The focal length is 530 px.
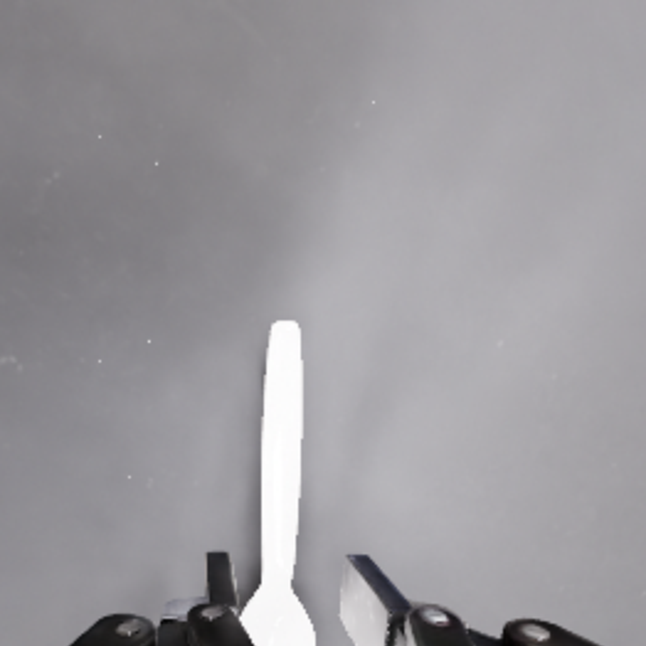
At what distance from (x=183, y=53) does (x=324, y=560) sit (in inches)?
6.62

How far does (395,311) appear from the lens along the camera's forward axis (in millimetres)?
193

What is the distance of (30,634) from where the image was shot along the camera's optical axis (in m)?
0.157

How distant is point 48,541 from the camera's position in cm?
16.1

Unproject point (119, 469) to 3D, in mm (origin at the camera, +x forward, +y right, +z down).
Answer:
(169, -71, 51)

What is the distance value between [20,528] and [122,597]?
0.150 feet

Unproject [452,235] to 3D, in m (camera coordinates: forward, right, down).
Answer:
(0.198, 0.034, -0.021)

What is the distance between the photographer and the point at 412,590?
19.4 centimetres

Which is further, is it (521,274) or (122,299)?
(521,274)

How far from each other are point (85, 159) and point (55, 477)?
10.2 centimetres

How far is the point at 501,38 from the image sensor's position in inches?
7.94

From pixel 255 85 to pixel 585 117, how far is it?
98 mm

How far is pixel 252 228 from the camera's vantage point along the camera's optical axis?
7.19 inches

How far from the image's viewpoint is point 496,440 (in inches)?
7.92

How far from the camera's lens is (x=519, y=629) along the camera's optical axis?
4.53 inches

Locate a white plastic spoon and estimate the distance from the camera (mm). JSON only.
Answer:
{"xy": [287, 642], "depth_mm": 179}
